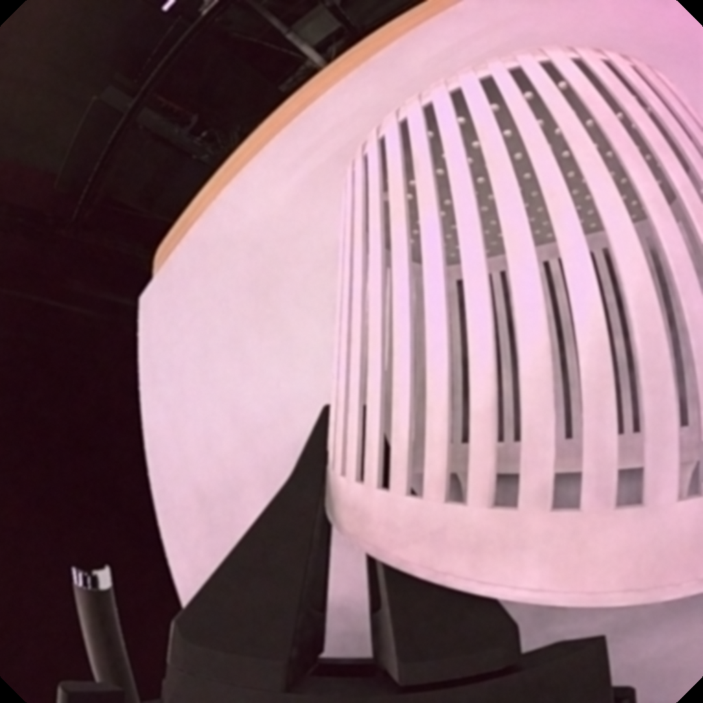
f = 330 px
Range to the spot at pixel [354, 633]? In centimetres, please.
approx. 14.6 centimetres

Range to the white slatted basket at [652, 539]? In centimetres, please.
approx. 2.0 centimetres

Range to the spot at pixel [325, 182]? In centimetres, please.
approx. 20.7 centimetres

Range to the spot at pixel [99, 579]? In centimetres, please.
approx. 8.8 centimetres

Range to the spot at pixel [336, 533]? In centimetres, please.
approx. 16.4 centimetres

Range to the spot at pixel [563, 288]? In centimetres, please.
approx. 10.9 centimetres

